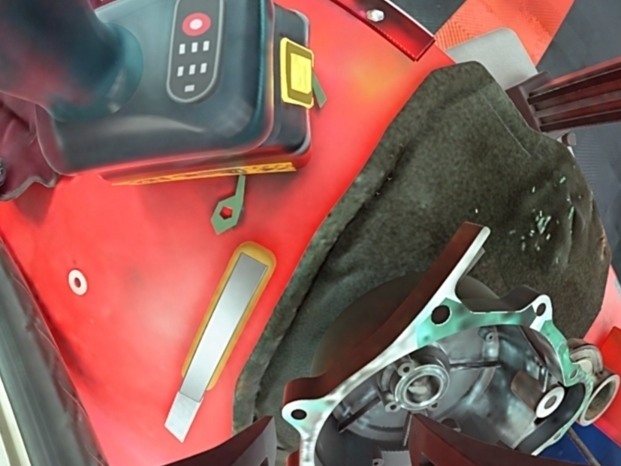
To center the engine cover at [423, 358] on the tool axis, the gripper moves 5.2 cm right and 1.5 cm down.
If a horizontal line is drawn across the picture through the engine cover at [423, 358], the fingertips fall below it.
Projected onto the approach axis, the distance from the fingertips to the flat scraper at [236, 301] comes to 7.7 cm.
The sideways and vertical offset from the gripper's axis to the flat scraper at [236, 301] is 5.7 cm left and 2.3 cm up.
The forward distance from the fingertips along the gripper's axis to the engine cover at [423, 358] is 8.1 cm.
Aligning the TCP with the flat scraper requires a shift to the left.
